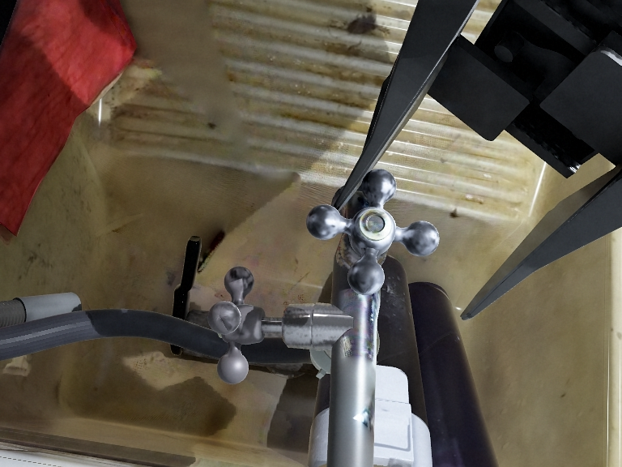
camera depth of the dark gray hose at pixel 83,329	39.8 centimetres.
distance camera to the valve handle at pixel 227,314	31.6 centimetres.
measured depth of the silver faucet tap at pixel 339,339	32.4 centimetres.
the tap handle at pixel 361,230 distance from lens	29.3 centimetres.
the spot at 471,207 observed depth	76.1 centimetres.
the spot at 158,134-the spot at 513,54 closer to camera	The spot at 513,54.
